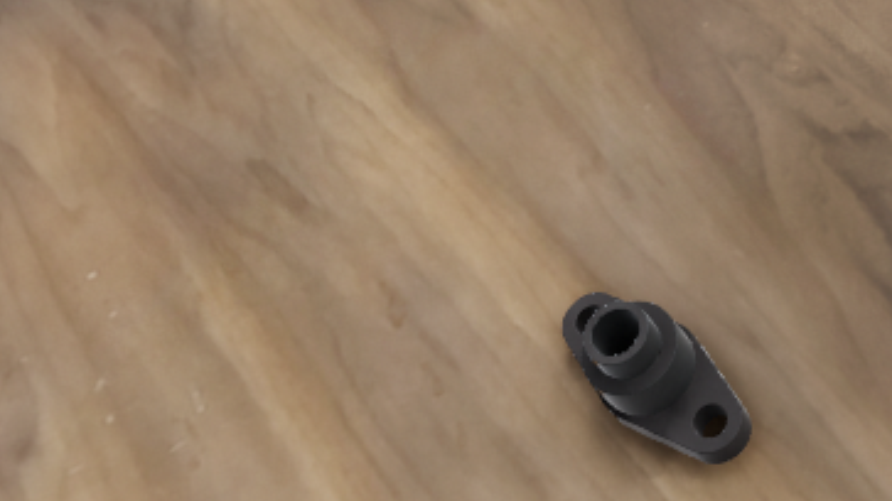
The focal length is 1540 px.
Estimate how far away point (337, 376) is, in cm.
74.7
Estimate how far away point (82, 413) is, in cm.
79.9
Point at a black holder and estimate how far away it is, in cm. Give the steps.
Position in the image: (635, 369)
Edge pixels: (609, 410), (702, 346)
Span in the image = √((702 − 609)² + (410 − 346)²) = 113 px
Physical span ≈ 4.9 cm
Depth = focal length × physical span ÷ span in the image = 1540 × 4.9 ÷ 113 = 66.8 cm
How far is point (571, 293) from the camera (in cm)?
71.9
